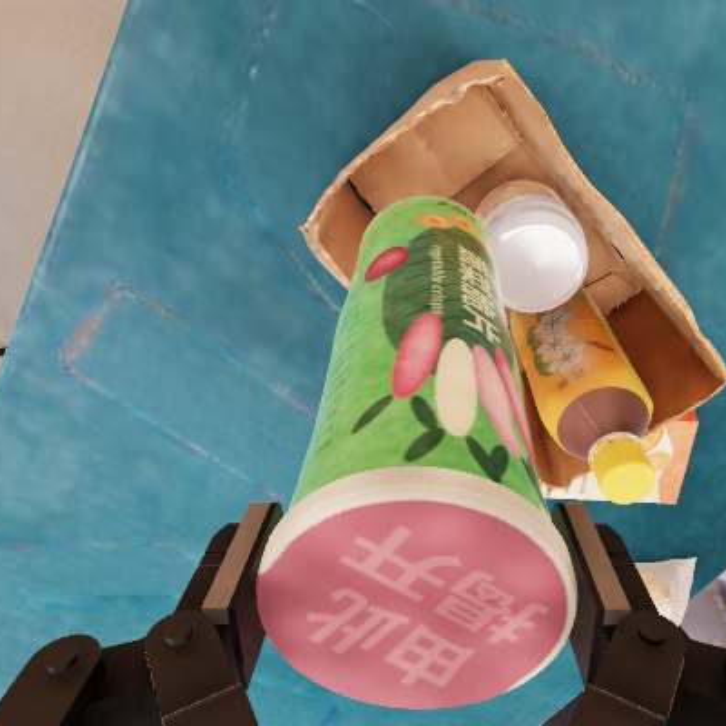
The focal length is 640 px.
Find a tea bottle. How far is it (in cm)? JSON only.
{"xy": [596, 371], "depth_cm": 37.4}
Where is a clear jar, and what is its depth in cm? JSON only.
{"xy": [503, 191], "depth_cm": 43.6}
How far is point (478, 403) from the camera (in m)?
0.157
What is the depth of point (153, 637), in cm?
11.5
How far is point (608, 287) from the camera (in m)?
0.502
